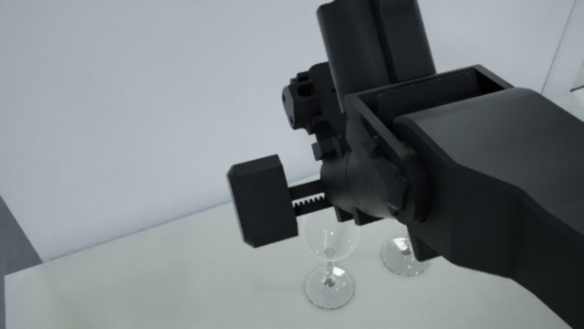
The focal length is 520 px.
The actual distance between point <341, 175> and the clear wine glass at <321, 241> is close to 16.6cm.
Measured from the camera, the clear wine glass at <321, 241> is 48.0cm away.
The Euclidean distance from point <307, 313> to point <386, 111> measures 36.6cm.
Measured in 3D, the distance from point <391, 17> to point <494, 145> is 9.8cm.
